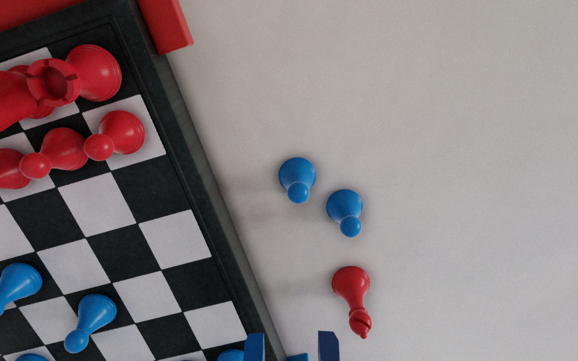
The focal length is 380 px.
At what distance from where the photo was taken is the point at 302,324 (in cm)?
17.9

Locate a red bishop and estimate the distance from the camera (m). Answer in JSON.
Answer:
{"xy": [356, 279], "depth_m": 0.162}

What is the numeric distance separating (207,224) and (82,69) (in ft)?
0.21

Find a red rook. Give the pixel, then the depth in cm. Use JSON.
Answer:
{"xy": [94, 72], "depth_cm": 11.0}

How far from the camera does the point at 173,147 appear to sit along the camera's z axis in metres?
0.13

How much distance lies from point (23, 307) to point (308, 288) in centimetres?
12.0

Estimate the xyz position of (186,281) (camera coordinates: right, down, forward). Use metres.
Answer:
(-0.041, 0.041, 0.150)

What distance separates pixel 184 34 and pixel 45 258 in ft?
0.33

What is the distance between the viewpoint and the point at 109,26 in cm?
11.5

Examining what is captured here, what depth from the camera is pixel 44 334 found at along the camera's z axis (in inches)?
6.29

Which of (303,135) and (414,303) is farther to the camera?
(414,303)

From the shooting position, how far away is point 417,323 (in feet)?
0.59

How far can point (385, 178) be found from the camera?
0.497 feet

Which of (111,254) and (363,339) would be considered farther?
(363,339)

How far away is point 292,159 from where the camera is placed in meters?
0.15

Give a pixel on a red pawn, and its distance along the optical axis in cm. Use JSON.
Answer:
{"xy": [68, 152], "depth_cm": 12.1}

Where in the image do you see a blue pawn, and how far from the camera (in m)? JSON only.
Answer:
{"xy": [345, 200], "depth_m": 0.148}

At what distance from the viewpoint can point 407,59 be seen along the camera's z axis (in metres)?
0.14

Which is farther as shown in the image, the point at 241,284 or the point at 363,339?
the point at 363,339

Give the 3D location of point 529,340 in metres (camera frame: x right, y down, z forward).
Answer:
(0.116, 0.077, 0.183)

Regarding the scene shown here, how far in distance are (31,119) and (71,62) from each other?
0.110ft
